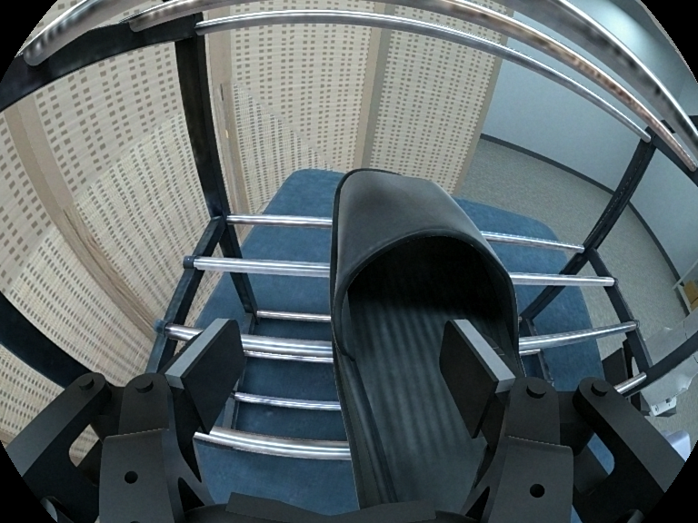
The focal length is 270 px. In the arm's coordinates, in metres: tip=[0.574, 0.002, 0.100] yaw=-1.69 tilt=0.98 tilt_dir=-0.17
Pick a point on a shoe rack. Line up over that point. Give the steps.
Shoe rack: pixel (183, 25)
Going straight down, the gripper lands at: (336, 372)
Offset right in the picture ≈ -0.101 m
Offset up in the picture ≈ 0.122 m
Picture right, in the arm's axes = (cos(yaw), sin(yaw)) = (cos(-1.69), sin(-1.69)) = (-0.119, -0.993)
Picture up, in the arm's axes = (-sin(yaw), cos(yaw)) = (0.993, -0.119)
Move = offset right × picture right + offset up × picture up = -0.101 × (-0.119, -0.993) + 0.122 × (0.993, -0.119) = (0.133, 0.086) m
Target = tip + move = (0.574, 0.002) + (0.133, 0.086) = (0.707, 0.088) m
Distance to move = √(0.133² + 0.086²) = 0.158 m
Lined up already (within 0.02 m)? 0.158 ≥ 0.02, so no
